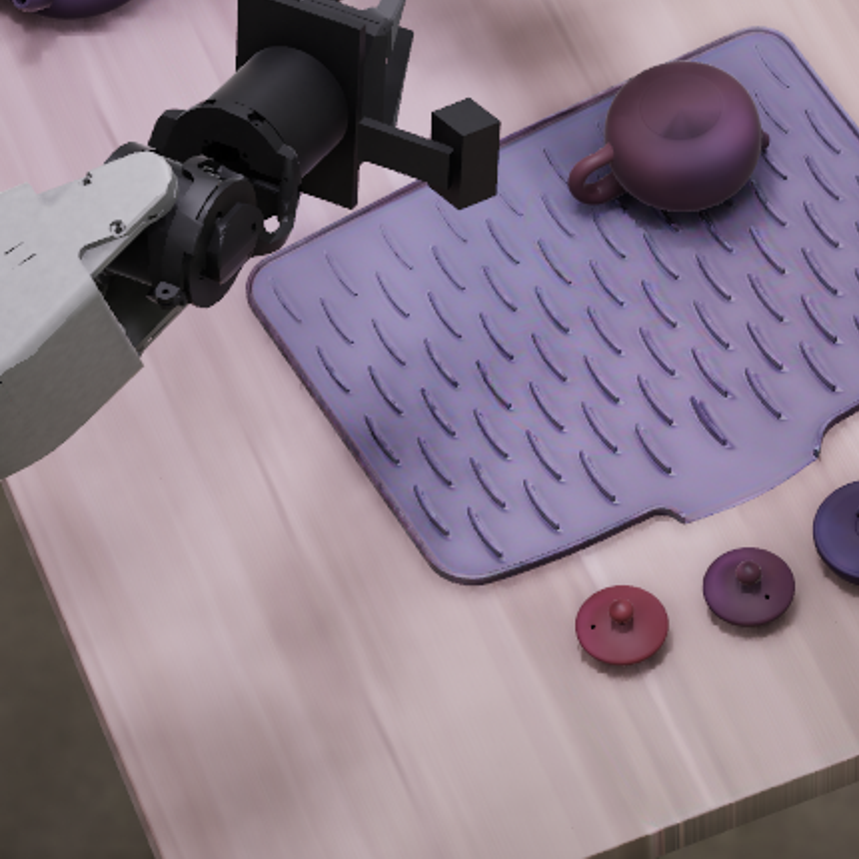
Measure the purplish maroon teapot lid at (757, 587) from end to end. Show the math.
True size ≈ 4.5 cm
Edge pixels: (703, 587), (794, 587)
Apparent size = 794 - 703 = 91 px
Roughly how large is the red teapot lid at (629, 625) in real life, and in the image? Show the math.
True size ≈ 4.6 cm
Edge pixels: (575, 625), (669, 625)
Apparent size = 669 - 575 = 94 px
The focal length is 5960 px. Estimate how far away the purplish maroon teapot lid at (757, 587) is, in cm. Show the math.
Distance from the camera = focal length · true size / apparent size = 5960 · 4.5 / 91 = 294.7 cm
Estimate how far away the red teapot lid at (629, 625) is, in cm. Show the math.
Distance from the camera = focal length · true size / apparent size = 5960 · 4.6 / 94 = 291.7 cm
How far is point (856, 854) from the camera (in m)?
3.697
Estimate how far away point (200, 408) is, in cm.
299.9
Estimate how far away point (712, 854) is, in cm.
369.7
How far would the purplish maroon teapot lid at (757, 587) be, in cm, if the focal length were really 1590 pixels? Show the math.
Distance from the camera = focal length · true size / apparent size = 1590 · 4.5 / 91 = 78.6 cm
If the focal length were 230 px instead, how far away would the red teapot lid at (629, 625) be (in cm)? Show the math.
Distance from the camera = focal length · true size / apparent size = 230 · 4.6 / 94 = 11.3 cm
